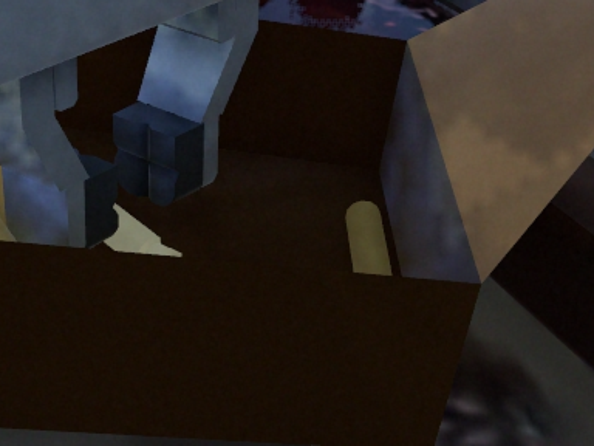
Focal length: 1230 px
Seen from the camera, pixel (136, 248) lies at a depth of 253 millimeters.
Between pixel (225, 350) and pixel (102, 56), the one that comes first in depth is pixel (225, 350).
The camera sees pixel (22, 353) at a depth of 215 millimeters.
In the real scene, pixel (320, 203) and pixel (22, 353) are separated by 98 millimeters, point to point.
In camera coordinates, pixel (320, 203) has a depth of 292 millimeters.
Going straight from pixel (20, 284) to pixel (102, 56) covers 100 millimeters.
